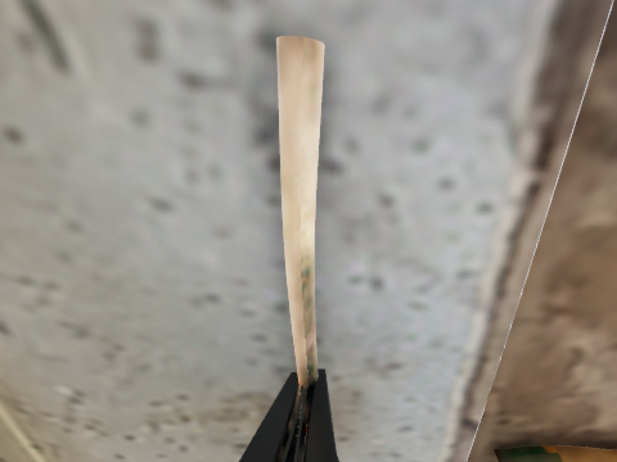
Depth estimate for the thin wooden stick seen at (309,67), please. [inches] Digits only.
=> 2
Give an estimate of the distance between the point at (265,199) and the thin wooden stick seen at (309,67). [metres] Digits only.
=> 0.05
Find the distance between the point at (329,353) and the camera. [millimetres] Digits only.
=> 117
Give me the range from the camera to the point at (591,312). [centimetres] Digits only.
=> 10
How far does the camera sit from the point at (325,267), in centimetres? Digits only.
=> 10
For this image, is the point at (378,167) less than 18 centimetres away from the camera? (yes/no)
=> Yes
